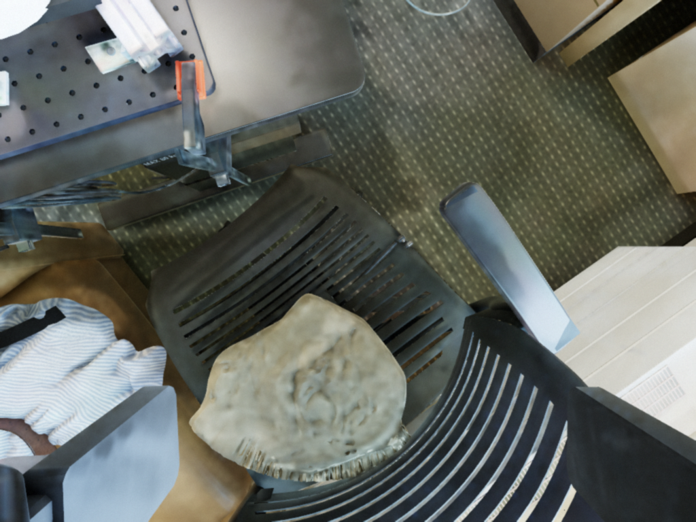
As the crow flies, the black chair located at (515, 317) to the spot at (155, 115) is 49 cm.
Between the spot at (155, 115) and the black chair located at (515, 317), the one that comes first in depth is the spot at (155, 115).
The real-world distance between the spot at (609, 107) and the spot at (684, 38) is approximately 26 cm.
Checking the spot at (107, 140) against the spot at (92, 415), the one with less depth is the spot at (107, 140).
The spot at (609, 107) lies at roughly 117 cm from the camera.
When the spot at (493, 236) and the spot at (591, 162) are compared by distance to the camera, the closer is the spot at (493, 236).
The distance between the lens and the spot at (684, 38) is 92 cm.
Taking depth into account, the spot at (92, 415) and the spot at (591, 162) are 131 cm apart.
